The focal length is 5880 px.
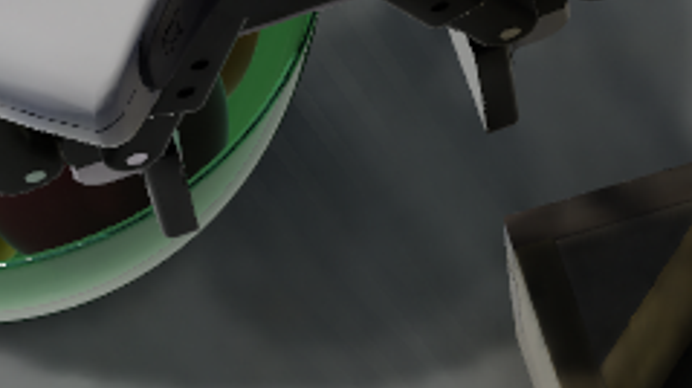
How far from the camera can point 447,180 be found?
1238 mm

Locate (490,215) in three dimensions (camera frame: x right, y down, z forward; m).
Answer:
(0.030, 0.005, 1.233)

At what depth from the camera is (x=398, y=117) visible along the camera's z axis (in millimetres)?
1246

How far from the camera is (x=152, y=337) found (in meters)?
1.23

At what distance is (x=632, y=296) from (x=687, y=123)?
86 millimetres

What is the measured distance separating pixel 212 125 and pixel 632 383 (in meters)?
0.10

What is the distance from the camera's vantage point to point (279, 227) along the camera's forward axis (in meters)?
1.24

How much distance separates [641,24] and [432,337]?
8.5cm

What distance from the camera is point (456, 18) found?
1042 mm

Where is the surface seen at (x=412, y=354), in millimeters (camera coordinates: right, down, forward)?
(14, 33, 1220)

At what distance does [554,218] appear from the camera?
3.846 feet

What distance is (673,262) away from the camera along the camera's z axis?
1169mm

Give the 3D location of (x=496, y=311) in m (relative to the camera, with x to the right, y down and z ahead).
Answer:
(0.031, 0.024, 1.223)

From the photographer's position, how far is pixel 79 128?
0.90m

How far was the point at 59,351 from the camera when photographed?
122.6 centimetres
